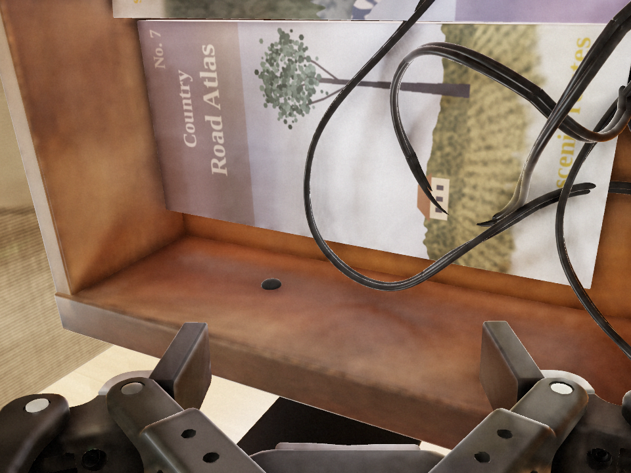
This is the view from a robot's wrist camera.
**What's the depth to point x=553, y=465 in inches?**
5.0

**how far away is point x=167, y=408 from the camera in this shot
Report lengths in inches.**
4.9

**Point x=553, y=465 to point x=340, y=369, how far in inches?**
3.6

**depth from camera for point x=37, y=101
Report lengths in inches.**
9.5

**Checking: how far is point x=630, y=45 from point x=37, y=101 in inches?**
9.0

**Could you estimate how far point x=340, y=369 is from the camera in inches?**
8.1

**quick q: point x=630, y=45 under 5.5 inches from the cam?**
nope

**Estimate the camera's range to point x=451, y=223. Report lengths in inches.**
9.2

